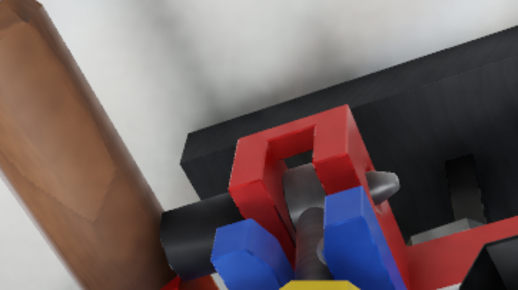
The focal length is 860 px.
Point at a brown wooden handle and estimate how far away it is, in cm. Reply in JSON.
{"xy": [0, 62], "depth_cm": 12.7}
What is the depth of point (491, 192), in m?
0.242
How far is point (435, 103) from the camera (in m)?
0.224
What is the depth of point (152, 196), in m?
0.155
